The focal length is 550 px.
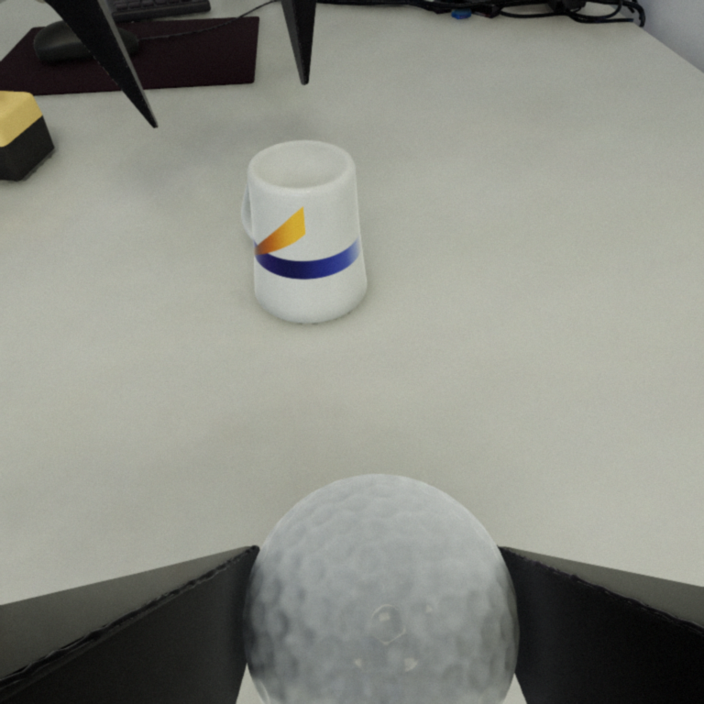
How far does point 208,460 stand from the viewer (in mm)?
314

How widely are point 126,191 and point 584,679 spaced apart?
0.542m

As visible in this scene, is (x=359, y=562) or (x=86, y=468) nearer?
(x=359, y=562)

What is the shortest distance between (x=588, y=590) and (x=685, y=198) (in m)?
0.535

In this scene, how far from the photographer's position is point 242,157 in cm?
55.6

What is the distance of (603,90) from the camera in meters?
0.657

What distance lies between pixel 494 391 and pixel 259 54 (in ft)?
2.058

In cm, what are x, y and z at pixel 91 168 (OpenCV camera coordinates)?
(-25.6, -18.0, 54.4)

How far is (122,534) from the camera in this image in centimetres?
28.4

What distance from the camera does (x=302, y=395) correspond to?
34.5cm

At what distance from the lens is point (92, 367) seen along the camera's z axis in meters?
0.364

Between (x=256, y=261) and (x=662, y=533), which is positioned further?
(x=256, y=261)

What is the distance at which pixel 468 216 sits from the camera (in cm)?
47.8

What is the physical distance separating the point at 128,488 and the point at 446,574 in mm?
269

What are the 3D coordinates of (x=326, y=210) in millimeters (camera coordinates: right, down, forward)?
(-15, -86, 335)

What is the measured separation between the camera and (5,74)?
27.81 inches

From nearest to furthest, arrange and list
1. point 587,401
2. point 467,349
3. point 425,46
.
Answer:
point 587,401 < point 467,349 < point 425,46
